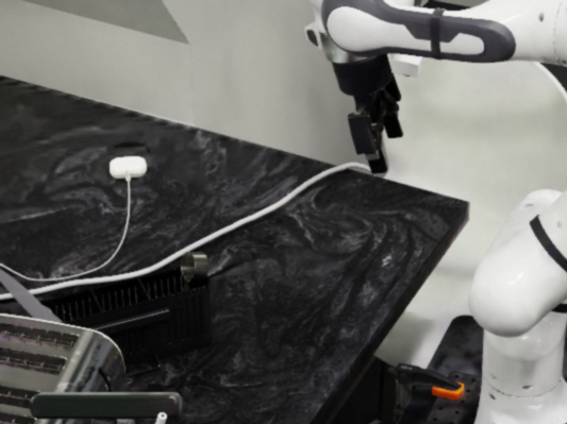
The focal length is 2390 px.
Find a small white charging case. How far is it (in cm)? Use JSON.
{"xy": [138, 167], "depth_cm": 383.7}
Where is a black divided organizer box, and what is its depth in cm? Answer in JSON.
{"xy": [155, 329], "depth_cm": 345.9}
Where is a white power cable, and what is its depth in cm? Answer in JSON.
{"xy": [52, 288], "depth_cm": 361.4}
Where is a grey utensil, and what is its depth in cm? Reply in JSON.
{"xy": [29, 306], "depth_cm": 337.1}
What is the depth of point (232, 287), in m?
3.627
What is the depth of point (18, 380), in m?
3.192
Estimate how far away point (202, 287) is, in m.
3.449
